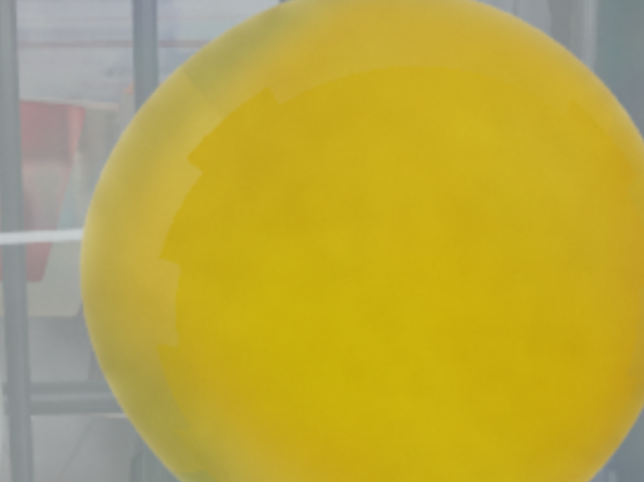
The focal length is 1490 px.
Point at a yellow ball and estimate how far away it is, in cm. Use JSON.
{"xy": [388, 259], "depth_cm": 14.4}
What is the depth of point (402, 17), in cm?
15.5
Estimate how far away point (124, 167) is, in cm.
16.3
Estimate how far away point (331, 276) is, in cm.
14.5
